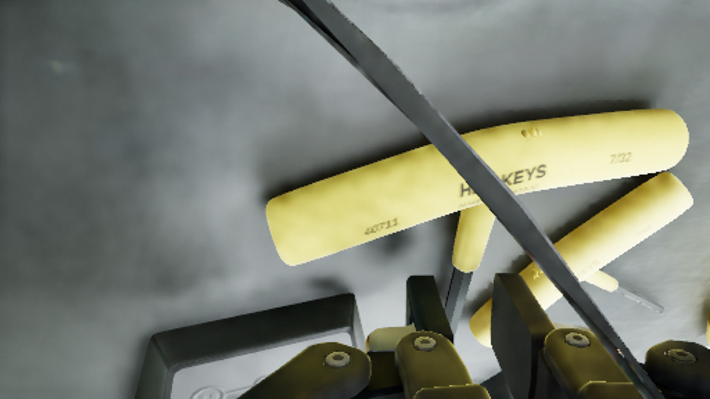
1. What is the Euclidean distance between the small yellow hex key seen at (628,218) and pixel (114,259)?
14.0 centimeters.
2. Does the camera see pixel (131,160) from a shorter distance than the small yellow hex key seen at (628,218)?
Yes.
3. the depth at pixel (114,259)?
13.6 centimeters.
